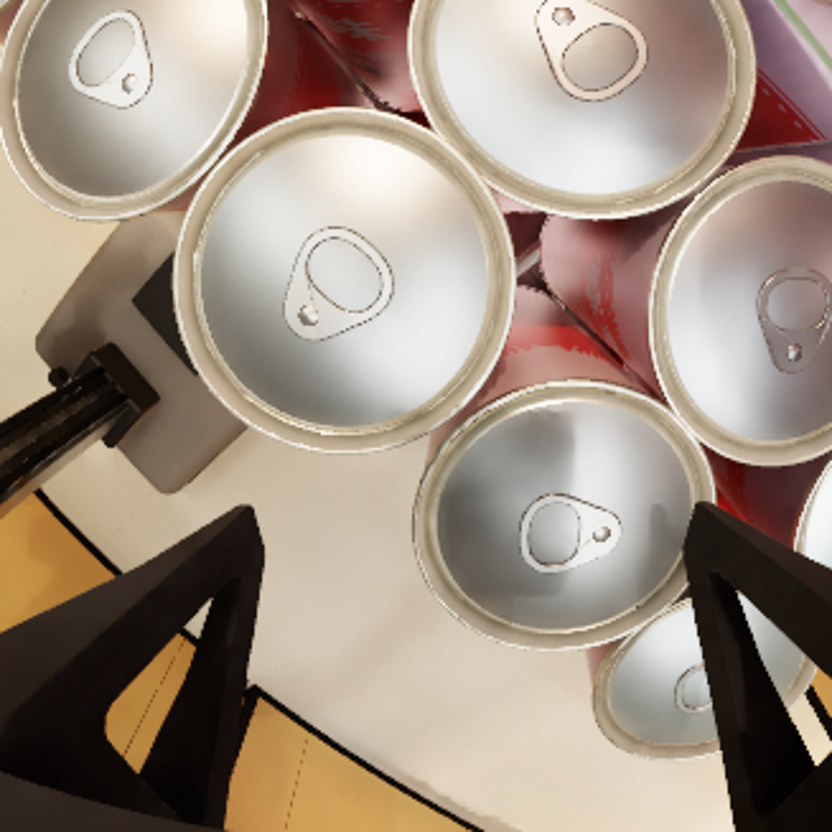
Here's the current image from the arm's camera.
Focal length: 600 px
Teleop check: in the wrist view, should I jog up or down to line up with the point at (382, 375), and how far? Use centimeters. No need to be exact. Don't use digits.
Up two centimetres
Quick check: fingertips to the point at (382, 375), along the approach axis, how far? Use centimeters. No need to be exact. Don't use digits.
Three centimetres
How far are you from the point at (250, 321)? Measure from the fingertips. Use centimeters. No need to be exact. Don't use digits.
Seven centimetres
Tell me whether the point at (382, 375) is left or right of the end effector.
Left
